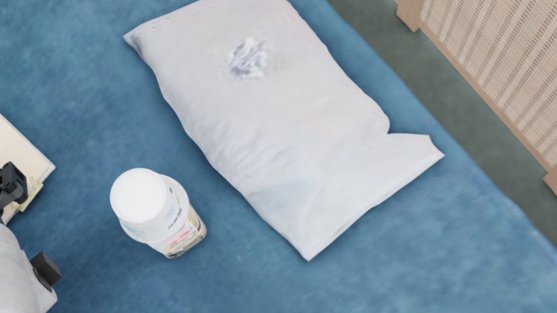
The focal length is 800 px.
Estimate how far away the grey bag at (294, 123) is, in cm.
102.0
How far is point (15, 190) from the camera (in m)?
0.819
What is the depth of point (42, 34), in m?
1.024
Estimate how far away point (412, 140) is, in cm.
98.1
